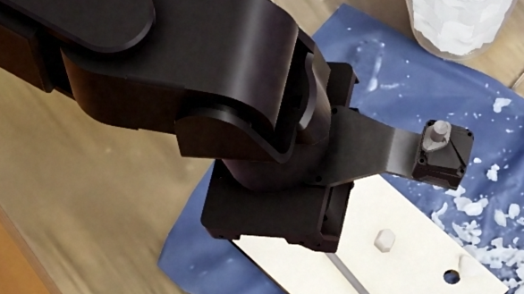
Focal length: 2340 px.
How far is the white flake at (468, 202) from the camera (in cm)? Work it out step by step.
Actual size ≈ 2.5 cm
Endpoints: (446, 191), (482, 209)
Size in the image = √((482 − 446)² + (209 − 191)²) = 40 px
Depth = focal length × actual size ÷ size in the image = 2340 × 2.5 ÷ 40 = 146.2 cm
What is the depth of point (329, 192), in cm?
121.1
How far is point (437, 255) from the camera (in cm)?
143.4
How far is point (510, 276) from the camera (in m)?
1.43
